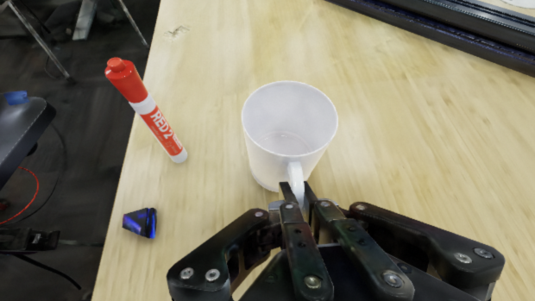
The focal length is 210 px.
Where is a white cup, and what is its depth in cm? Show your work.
Pixel: (273, 111)
Edge pixels: (260, 184), (305, 83)
Apparent span = sqrt((305 - 260)**2 + (184 - 83)**2) = 111 px
Real span ~ 10.1 cm
Distance from the camera = focal length * real span / apparent span = 210 * 10.1 / 111 = 19.1 cm
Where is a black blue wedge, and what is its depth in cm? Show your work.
Pixel: (147, 217)
Edge pixels: (138, 234), (140, 209)
Apparent span = sqrt((140 - 138)**2 + (234 - 209)**2) = 25 px
Real span ~ 2.2 cm
Distance from the camera = focal length * real span / apparent span = 210 * 2.2 / 25 = 18.5 cm
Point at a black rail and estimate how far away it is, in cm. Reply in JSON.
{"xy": [507, 28], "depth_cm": 27.8}
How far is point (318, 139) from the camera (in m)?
0.201
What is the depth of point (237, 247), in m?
0.098
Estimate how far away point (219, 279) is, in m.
0.076
